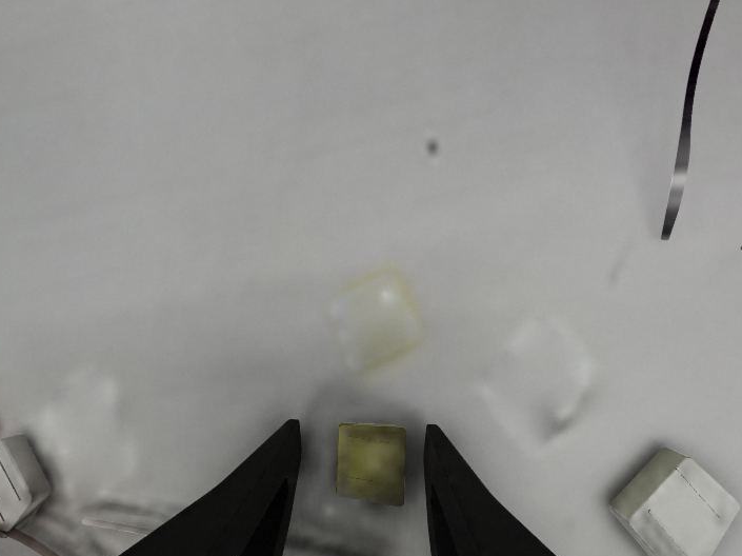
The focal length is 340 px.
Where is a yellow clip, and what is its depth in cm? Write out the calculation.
Pixel: (372, 476)
Edge pixels: (369, 501), (373, 423)
Span in pixels = √((373 − 369)² + (501 − 423)²) = 78 px
Actual span ≈ 2.2 cm
Distance from the camera = focal length × actual span ÷ span in pixels = 340 × 2.2 ÷ 78 = 9.6 cm
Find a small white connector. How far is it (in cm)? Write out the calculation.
Pixel: (667, 522)
Edge pixels: (645, 551), (713, 479)
Span in pixels = √((713 − 645)² + (551 − 479)²) = 99 px
Actual span ≈ 2.7 cm
Distance from the camera = focal length × actual span ÷ span in pixels = 340 × 2.7 ÷ 99 = 9.3 cm
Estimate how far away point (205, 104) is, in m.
0.119
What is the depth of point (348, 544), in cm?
10.1
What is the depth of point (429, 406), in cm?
10.5
